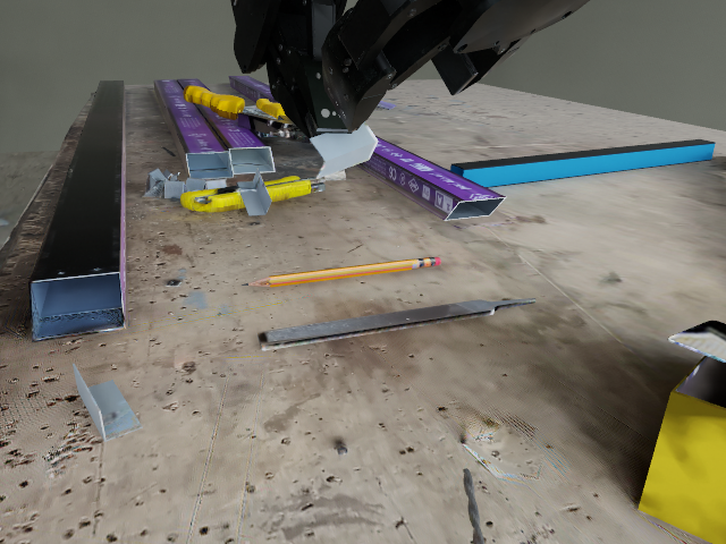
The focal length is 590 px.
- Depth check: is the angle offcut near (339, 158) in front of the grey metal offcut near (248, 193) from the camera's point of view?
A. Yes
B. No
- A
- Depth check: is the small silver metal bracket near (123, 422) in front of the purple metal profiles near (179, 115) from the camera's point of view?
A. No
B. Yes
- B
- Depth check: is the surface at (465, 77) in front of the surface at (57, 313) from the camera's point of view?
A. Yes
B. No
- A
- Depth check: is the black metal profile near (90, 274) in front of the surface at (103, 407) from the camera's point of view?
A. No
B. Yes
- A
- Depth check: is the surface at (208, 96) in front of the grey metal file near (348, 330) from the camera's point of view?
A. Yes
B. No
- B
